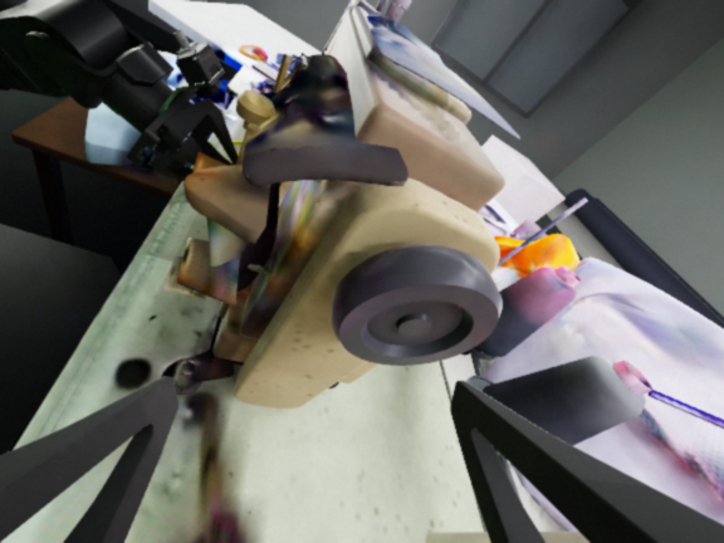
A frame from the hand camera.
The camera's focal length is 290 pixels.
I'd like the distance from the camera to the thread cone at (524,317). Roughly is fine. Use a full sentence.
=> The distance between the camera and the thread cone at (524,317) comes out to 40 centimetres.
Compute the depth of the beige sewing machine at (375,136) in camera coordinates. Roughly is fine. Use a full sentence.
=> In this image, the depth of the beige sewing machine at (375,136) is roughly 15 centimetres.
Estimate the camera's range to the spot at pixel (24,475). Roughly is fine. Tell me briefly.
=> The depth of the spot at pixel (24,475) is 5 centimetres.
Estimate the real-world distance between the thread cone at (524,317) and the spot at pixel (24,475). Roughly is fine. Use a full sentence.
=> As the crow flies, the thread cone at (524,317) to the spot at pixel (24,475) is 44 centimetres.
